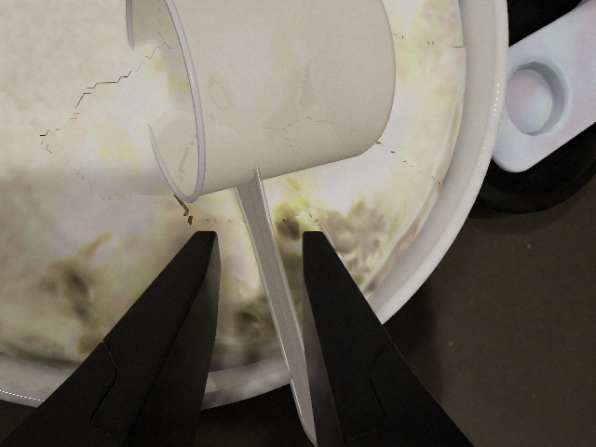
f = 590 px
- lens-to-white bowl at pixel x=476, y=150 distance: 14.4 centimeters
- the creamy white food at pixel x=113, y=155 along-axis offset from fingertips: 2.4 centimeters
- the white bowl at pixel x=476, y=150 side relative to gripper (left/right): right
- the creamy white food at pixel x=113, y=155 sideways correction: 3.5 centimeters left
